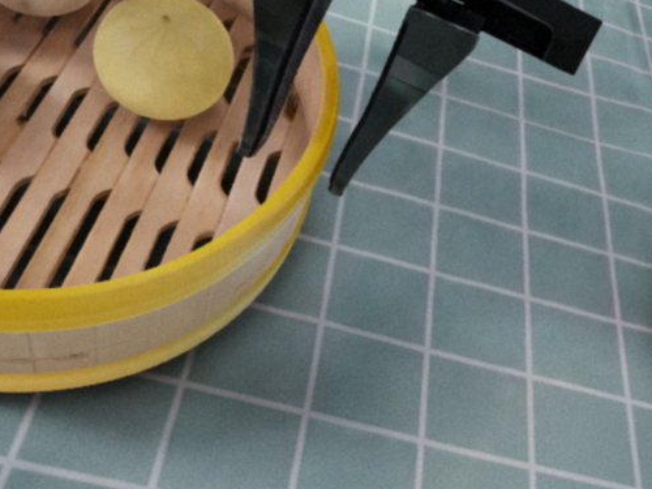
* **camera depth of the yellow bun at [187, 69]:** 25.6 cm
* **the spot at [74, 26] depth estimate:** 29.5 cm
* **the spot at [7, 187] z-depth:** 24.6 cm
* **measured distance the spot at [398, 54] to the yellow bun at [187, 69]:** 8.9 cm
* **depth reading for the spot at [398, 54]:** 20.8 cm
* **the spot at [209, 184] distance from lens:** 27.0 cm
